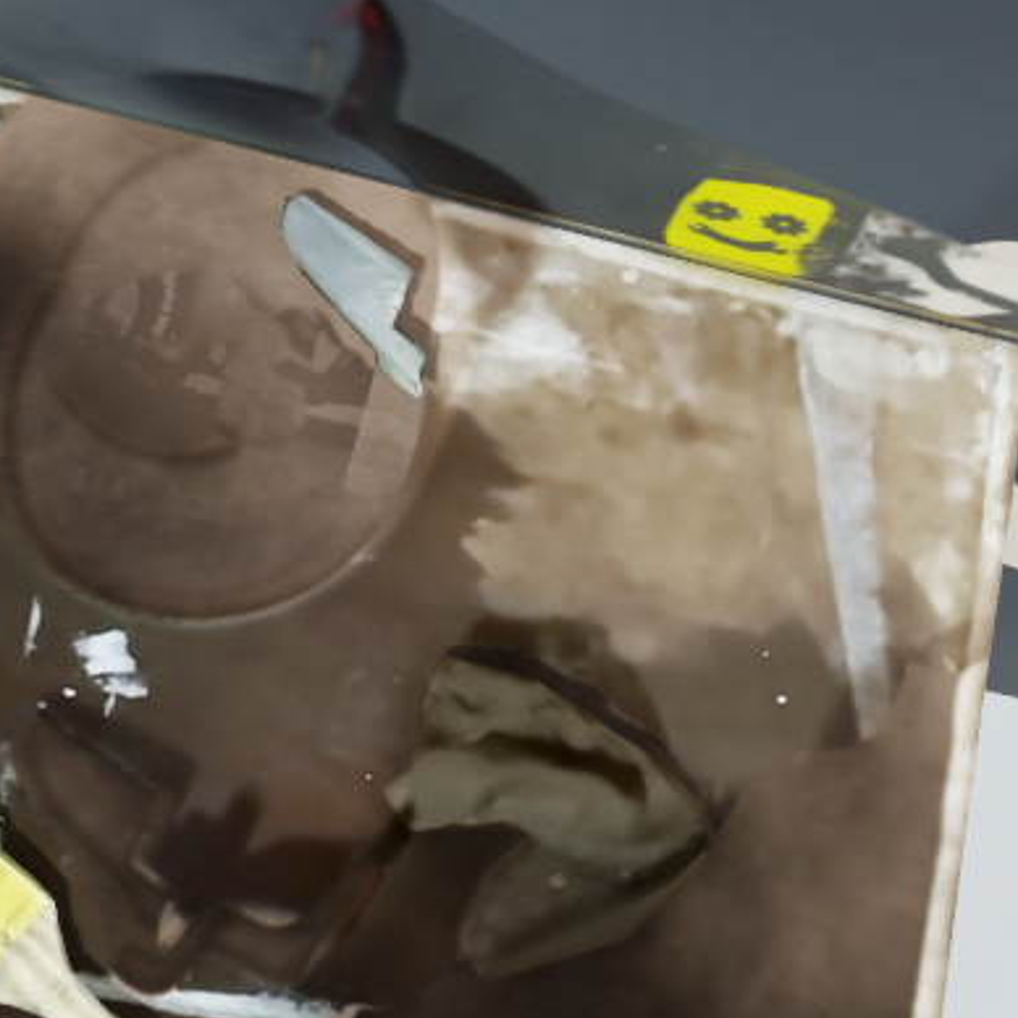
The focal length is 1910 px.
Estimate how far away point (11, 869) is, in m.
0.710
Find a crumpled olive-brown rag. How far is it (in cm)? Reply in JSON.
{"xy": [594, 840], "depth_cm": 75.7}
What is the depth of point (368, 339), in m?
0.805
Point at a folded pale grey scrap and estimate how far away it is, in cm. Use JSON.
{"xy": [316, 240], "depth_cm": 82.4}
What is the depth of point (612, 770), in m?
0.766
